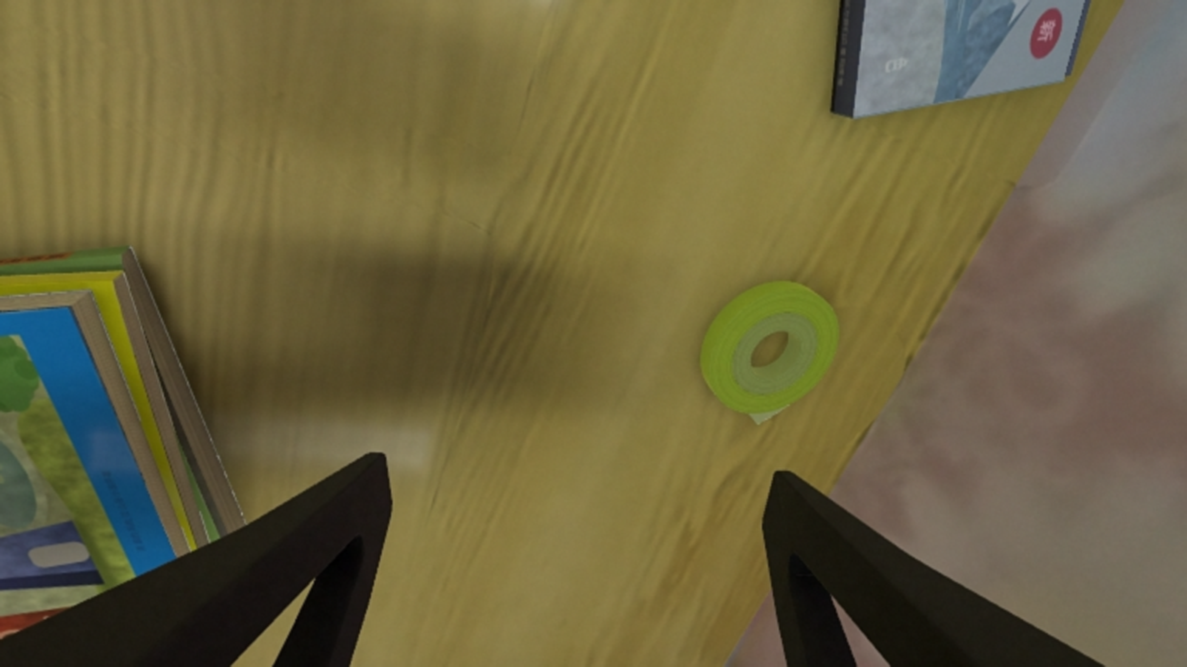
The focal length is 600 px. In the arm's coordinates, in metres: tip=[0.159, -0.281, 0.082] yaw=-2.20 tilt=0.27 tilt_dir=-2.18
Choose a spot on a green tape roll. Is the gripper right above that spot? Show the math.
Green tape roll: at (755, 309)
Going straight down, the gripper lands at: (491, 235)
Offset right in the picture ≈ 0.117 m
Offset up in the picture ≈ -0.036 m
Picture right, in the arm's axes = (cos(yaw), sin(yaw)) = (cos(-2.20), sin(-2.20)) = (-0.589, -0.808)
Picture up, in the arm's axes = (-sin(yaw), cos(yaw)) = (0.808, -0.589)
Move = offset right × picture right + offset up × picture up = 0.117 × (-0.589, -0.808) + (-0.036) × (0.808, -0.589) = (-0.098, -0.073) m
Target = tip + move = (0.159, -0.281) + (-0.098, -0.073) = (0.061, -0.354) m
Length of the move = √((-0.098)² + (-0.073)²) = 0.122 m
Lined up (within 0.02 m)? 0.122 ≥ 0.02, so no
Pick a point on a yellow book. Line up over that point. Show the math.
Yellow book: at (101, 284)
Going straight down, the gripper lands at: (491, 235)
Offset right in the picture ≈ -0.120 m
Offset up in the picture ≈ -0.002 m
Picture right, in the arm's axes = (cos(yaw), sin(yaw)) = (cos(-2.20), sin(-2.20)) = (-0.589, -0.808)
Picture up, in the arm's axes = (-sin(yaw), cos(yaw)) = (0.808, -0.589)
Move = offset right × picture right + offset up × picture up = -0.120 × (-0.589, -0.808) + (-0.002) × (0.808, -0.589) = (0.069, 0.098) m
Target = tip + move = (0.159, -0.281) + (0.069, 0.098) = (0.228, -0.183) m
Length of the move = √(0.069² + 0.098²) = 0.120 m
Lined up before moving (within 0.02 m)? 0.120 ≥ 0.02, so no
